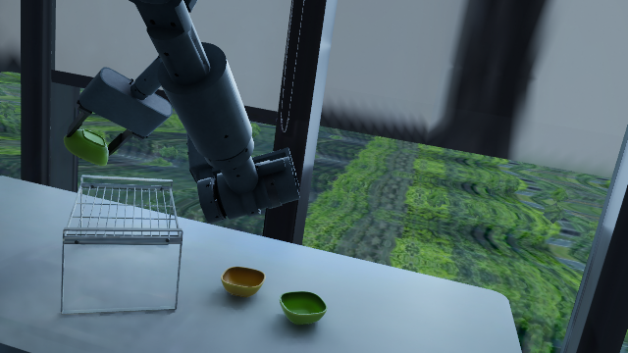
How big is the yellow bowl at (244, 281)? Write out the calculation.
Physical span ≈ 9.6 cm
Opposite edges: (220, 277), (261, 285)
Apparent span = sqrt((261 - 220)^2 + (285 - 277)^2) = 42 px
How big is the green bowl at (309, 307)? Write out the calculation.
Physical span ≈ 9.7 cm
Opposite edges: (281, 307), (327, 307)
Apparent span = 327 - 281 = 46 px
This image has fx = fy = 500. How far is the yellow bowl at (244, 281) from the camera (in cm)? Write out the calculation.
Depth = focal length * physical span / apparent span = 500 * 9.6 / 42 = 114.3 cm
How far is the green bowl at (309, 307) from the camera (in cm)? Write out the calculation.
Depth = focal length * physical span / apparent span = 500 * 9.7 / 46 = 105.4 cm
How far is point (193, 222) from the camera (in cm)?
148.4
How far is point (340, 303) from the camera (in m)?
1.133
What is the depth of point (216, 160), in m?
0.611
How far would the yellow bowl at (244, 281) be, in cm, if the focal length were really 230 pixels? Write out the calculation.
Depth = focal length * physical span / apparent span = 230 * 9.6 / 42 = 52.6 cm
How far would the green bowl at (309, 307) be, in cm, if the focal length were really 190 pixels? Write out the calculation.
Depth = focal length * physical span / apparent span = 190 * 9.7 / 46 = 40.1 cm
